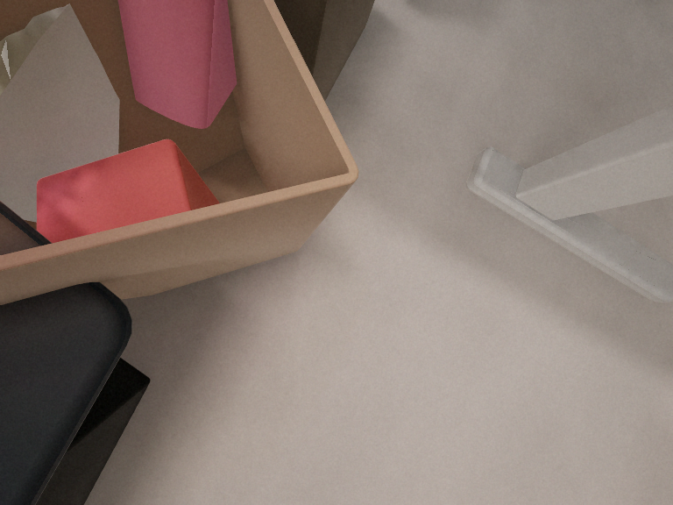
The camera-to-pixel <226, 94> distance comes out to 19.1 centimeters.
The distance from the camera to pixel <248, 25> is 12.0 centimeters.
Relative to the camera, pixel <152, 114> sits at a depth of 20.2 centimeters.
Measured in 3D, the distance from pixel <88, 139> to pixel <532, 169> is 50.0 centimeters.
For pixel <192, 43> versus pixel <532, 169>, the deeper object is pixel <532, 169>.
